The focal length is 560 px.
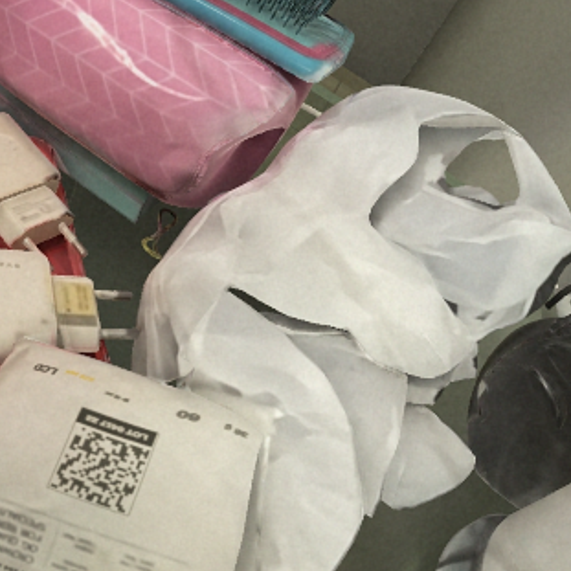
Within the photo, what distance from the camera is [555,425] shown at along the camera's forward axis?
28.4 cm

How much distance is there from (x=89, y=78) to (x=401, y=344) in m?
0.174

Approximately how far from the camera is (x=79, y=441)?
0.506ft

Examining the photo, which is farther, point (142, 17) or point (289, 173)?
point (289, 173)

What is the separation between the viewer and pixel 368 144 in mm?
243

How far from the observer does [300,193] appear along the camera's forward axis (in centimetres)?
23.1

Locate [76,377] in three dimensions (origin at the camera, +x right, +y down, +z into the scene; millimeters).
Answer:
(-65, 30, 167)

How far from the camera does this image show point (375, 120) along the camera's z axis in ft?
0.802

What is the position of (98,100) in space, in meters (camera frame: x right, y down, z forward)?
(-0.077, -0.077, 0.215)

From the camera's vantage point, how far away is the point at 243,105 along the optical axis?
0.683ft

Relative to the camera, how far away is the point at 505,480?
277 mm

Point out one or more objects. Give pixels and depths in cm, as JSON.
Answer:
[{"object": "blue hairbrush", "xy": [263, 15], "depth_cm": 21.3}, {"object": "white plastic bag", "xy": [399, 302], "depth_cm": 24.0}]

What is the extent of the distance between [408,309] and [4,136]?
197 millimetres

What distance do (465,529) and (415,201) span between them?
0.167 m

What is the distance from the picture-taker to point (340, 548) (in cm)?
17.1

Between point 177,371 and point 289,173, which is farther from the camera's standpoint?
point 289,173

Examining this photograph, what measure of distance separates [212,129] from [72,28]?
0.246 ft

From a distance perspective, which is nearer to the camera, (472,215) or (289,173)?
(289,173)
